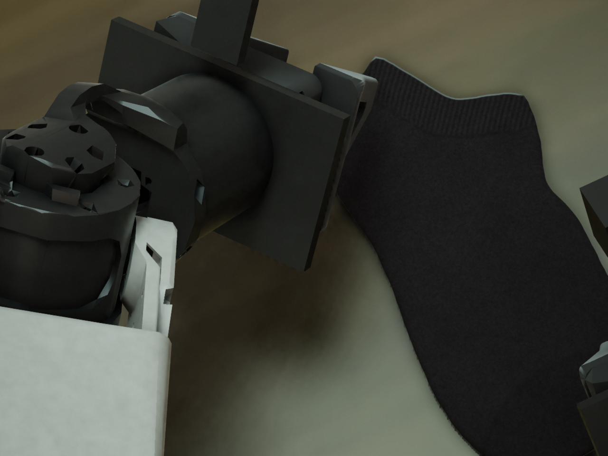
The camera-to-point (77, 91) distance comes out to 80.3 cm.
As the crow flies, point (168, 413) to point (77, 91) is 21.2 cm.
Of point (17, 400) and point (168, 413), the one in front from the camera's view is point (17, 400).
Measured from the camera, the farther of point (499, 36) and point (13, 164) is point (499, 36).
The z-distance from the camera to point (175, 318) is 99.1 cm.
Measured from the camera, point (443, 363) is 95.8 cm away.
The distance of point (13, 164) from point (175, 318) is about 23.5 cm.
